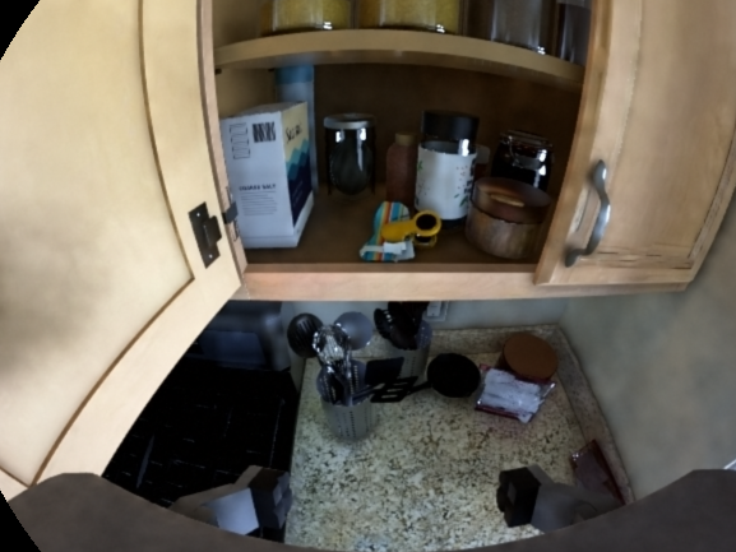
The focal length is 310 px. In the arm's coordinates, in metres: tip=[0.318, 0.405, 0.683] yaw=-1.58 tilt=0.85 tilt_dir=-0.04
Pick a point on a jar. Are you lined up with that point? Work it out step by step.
Jar: pixel (433, 185)
Going straight down, the gripper lands at: (381, 548)
Offset right in the picture ≈ 0.052 m
Offset up in the picture ≈ 0.332 m
Picture right, in the arm's axes = (cos(yaw), sin(yaw)) = (cos(-1.58), sin(-1.58)) = (-0.009, -1.000)
Picture up, in the arm's axes = (-sin(yaw), cos(yaw)) = (1.000, -0.009)
Move = offset right × picture right + offset up × picture up = 0.052 × (-0.009, -1.000) + 0.332 × (1.000, -0.009) = (0.332, -0.055) m
Goal = tip + move = (0.318, 0.405) + (0.332, -0.055) = (0.650, 0.350) m
Length of the move = √(0.332² + (-0.055)²) = 0.337 m
Lined up (within 0.02 m)? 0.337 ≥ 0.02, so no
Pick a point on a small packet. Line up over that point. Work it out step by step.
Small packet: pixel (403, 235)
Going straight down, the gripper lands at: (381, 548)
Offset right in the picture ≈ 0.016 m
Offset up in the picture ≈ 0.285 m
Picture right, in the arm's axes = (cos(yaw), sin(yaw)) = (cos(-1.58), sin(-1.58)) = (-0.009, -1.000)
Picture up, in the arm's axes = (-sin(yaw), cos(yaw)) = (1.000, -0.009)
Move = offset right × picture right + offset up × picture up = 0.016 × (-0.009, -1.000) + 0.285 × (1.000, -0.009) = (0.285, -0.019) m
Goal = tip + move = (0.318, 0.405) + (0.285, -0.019) = (0.603, 0.386) m
Length of the move = √(0.285² + (-0.019)²) = 0.286 m
Lined up before moving (within 0.02 m)? 0.286 ≥ 0.02, so no
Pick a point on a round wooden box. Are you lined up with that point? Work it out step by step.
Round wooden box: pixel (491, 217)
Going straight down, the gripper lands at: (381, 548)
Offset right in the picture ≈ 0.120 m
Offset up in the picture ≈ 0.292 m
Picture right, in the arm's axes = (cos(yaw), sin(yaw)) = (cos(-1.58), sin(-1.58)) = (-0.009, -1.000)
Picture up, in the arm's axes = (-sin(yaw), cos(yaw)) = (1.000, -0.009)
Move = offset right × picture right + offset up × picture up = 0.120 × (-0.009, -1.000) + 0.292 × (1.000, -0.009) = (0.291, -0.123) m
Goal = tip + move = (0.318, 0.405) + (0.291, -0.123) = (0.609, 0.282) m
Length of the move = √(0.291² + (-0.123)²) = 0.316 m
Lined up (within 0.02 m)? 0.316 ≥ 0.02, so no
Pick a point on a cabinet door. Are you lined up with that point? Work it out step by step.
Cabinet door: pixel (675, 162)
Going straight down, the gripper lands at: (381, 548)
Offset right in the picture ≈ 0.337 m
Offset up in the picture ≈ 0.243 m
Picture right, in the arm's axes = (cos(yaw), sin(yaw)) = (cos(-1.58), sin(-1.58)) = (-0.009, -1.000)
Picture up, in the arm's axes = (-sin(yaw), cos(yaw)) = (1.000, -0.009)
Move = offset right × picture right + offset up × picture up = 0.337 × (-0.009, -1.000) + 0.243 × (1.000, -0.009) = (0.240, -0.339) m
Goal = tip + move = (0.318, 0.405) + (0.240, -0.339) = (0.558, 0.066) m
Length of the move = √(0.240² + (-0.339)²) = 0.415 m
Lined up (within 0.02 m)? 0.415 ≥ 0.02, so no
